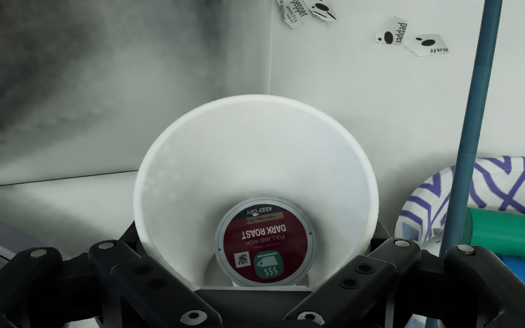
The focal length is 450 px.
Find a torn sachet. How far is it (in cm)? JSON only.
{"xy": [426, 42], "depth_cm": 36.4}
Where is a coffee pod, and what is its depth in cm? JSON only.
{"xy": [251, 232], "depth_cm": 22.0}
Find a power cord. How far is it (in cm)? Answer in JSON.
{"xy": [460, 188], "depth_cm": 21.0}
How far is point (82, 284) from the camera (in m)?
0.136
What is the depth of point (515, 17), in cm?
38.3
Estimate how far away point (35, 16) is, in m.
0.186
